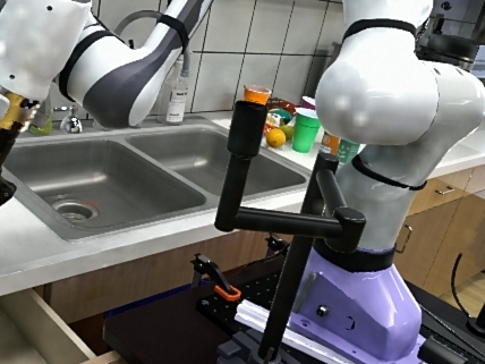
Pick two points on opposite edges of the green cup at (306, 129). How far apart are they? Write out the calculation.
True size: about 14.0 cm
Edges: (303, 153), (309, 108)
Apparent size = sqrt((309 - 303)^2 + (153 - 108)^2) = 45 px
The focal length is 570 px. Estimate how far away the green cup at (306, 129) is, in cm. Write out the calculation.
Distance from the camera = focal length * true size / apparent size = 570 * 14.0 / 45 = 177.3 cm
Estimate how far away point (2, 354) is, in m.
0.951
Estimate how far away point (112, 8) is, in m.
1.517
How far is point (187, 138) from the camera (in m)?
1.743
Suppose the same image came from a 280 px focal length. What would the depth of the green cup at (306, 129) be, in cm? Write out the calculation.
Distance from the camera = focal length * true size / apparent size = 280 * 14.0 / 45 = 87.1 cm
